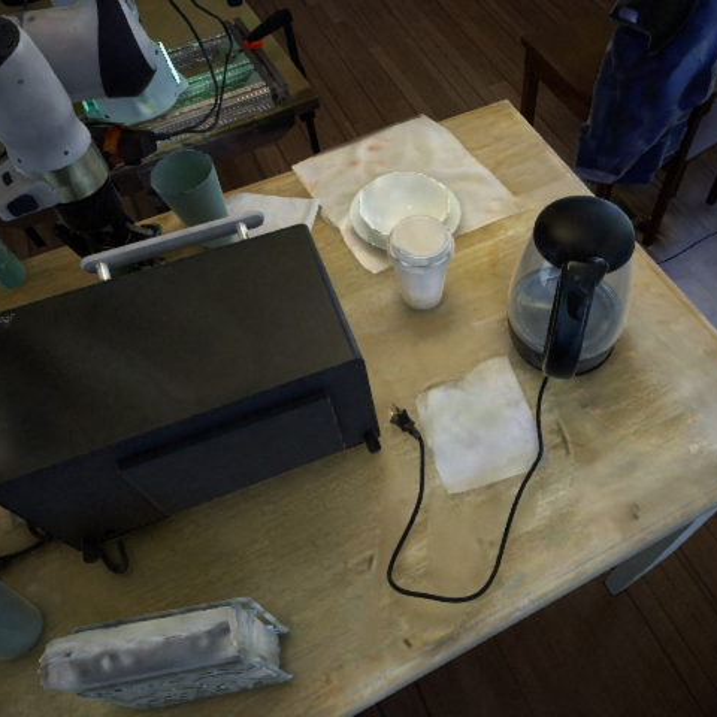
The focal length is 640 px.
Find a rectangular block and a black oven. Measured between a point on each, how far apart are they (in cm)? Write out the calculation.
Rectangular block: at (145, 680), depth: about 54.1 cm
Black oven: at (139, 359), depth: about 63.0 cm
Offset across the image: about 27.6 cm
Depth offset = 63.0 - 54.1 = 8.9 cm
Total distance = sqrt(offset across the image^2 + depth offset^2) = sqrt(27.6^2 + 8.9^2) = 29.0 cm
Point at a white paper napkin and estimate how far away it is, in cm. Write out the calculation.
Pixel: (493, 411)
Opposite edges: (428, 445), (528, 407)
Size in pixels = sqrt((528 - 428)^2 + (445 - 407)^2) = 107 px
Physical size: about 14.0 cm
Distance from the camera = focal length * physical size / size in pixels = 640 * 14.0 / 107 = 83.7 cm
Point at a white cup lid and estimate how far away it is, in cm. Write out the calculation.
Pixel: (420, 248)
Opposite edges: (386, 244), (454, 244)
Size in pixels = 454 - 386 = 68 px
Physical size: about 8.8 cm
Distance from the camera = focal length * physical size / size in pixels = 640 * 8.8 / 68 = 82.8 cm
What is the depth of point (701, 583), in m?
1.583
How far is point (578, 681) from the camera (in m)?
1.465
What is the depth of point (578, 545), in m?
0.736
